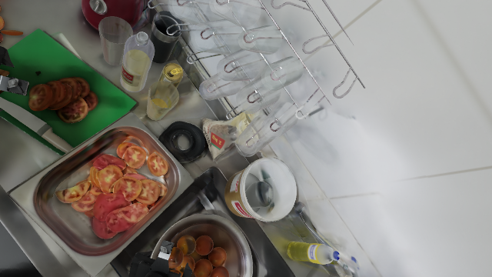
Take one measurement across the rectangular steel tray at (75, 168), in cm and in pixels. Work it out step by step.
True size ≈ 26.3 cm
Opposite edges: (68, 151), (143, 230)
Size in pixels = √((143 - 68)² + (230 - 151)²) = 109 px
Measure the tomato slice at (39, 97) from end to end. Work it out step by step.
True size ≈ 6.2 cm
Opposite edges: (29, 97), (54, 97)
Size in pixels = 54 - 29 = 25 px
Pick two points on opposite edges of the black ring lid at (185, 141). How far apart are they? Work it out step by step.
True size ≈ 13.6 cm
Opposite edges: (170, 124), (199, 156)
Size in pixels = √((199 - 170)² + (156 - 124)²) = 43 px
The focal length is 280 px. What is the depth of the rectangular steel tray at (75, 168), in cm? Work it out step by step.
Depth = focal length · true size / size in pixels = 280 · 26.3 / 109 = 67.6 cm
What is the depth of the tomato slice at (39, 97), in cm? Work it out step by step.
Depth = focal length · true size / size in pixels = 280 · 6.2 / 25 = 69.4 cm
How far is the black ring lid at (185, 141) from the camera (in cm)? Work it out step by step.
Depth = focal length · true size / size in pixels = 280 · 13.6 / 43 = 88.6 cm
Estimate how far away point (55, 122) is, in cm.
73.9
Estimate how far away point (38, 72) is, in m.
0.750
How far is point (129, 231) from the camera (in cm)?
72.0
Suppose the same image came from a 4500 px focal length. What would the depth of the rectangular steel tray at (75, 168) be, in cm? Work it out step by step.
Depth = focal length · true size / size in pixels = 4500 · 26.3 / 109 = 1085.8 cm
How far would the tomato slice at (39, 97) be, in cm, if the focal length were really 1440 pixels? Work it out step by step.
Depth = focal length · true size / size in pixels = 1440 · 6.2 / 25 = 357.1 cm
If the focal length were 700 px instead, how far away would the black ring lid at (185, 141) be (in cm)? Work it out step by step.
Depth = focal length · true size / size in pixels = 700 · 13.6 / 43 = 221.4 cm
